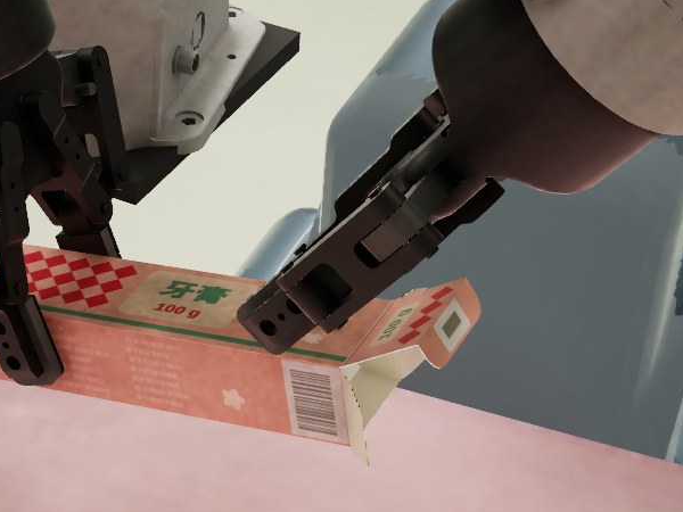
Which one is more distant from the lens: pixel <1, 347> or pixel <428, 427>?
pixel <428, 427>
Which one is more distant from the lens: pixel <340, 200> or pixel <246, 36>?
pixel <246, 36>
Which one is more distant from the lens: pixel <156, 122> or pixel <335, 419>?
pixel <156, 122>
